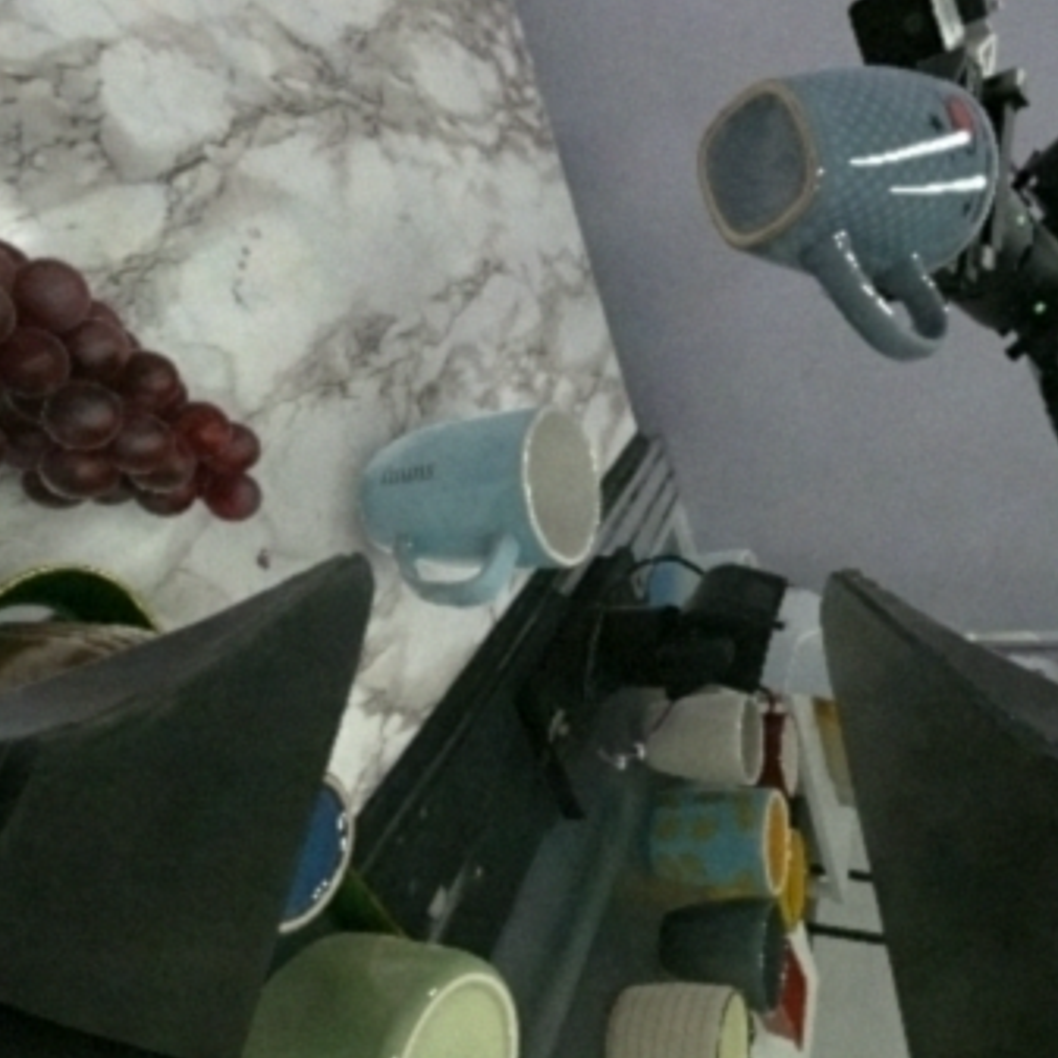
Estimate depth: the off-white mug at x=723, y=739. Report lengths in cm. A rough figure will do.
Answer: 68 centimetres.
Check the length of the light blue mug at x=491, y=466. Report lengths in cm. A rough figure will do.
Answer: 12 centimetres.
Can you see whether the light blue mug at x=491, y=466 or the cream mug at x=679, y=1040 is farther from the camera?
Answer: The cream mug.
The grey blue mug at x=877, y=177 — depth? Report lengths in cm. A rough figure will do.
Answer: 23 centimetres.
